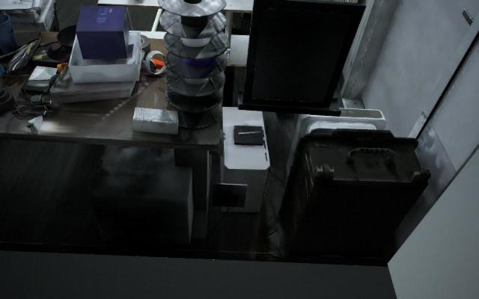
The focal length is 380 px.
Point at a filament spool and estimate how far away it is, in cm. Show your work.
Location: (213, 62)
Endpoints: (166, 65), (226, 57)
Size in pixels = sqrt((226 - 166)^2 + (65 - 57)^2) = 61 px
True size: about 20.1 cm
Depth = focal length * true size / size in pixels = 380 * 20.1 / 61 = 125.2 cm
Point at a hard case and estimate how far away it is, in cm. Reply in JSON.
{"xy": [326, 185], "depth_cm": 140.7}
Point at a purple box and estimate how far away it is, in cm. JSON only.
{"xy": [104, 34], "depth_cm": 123.7}
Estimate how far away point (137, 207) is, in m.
1.580
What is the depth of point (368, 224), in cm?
162.0
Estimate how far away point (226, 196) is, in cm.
144.7
